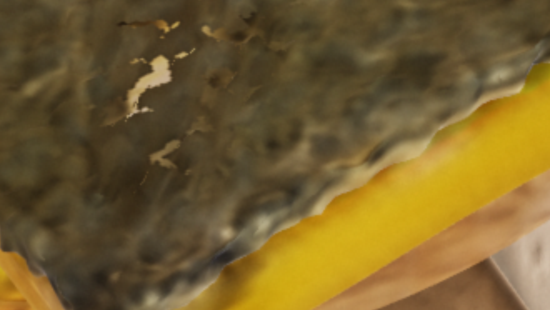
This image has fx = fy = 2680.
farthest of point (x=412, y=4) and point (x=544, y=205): Point (x=544, y=205)
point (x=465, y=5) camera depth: 34 centimeters
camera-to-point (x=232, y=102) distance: 34 centimeters
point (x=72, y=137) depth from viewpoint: 34 centimeters
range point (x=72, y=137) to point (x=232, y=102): 2 centimeters
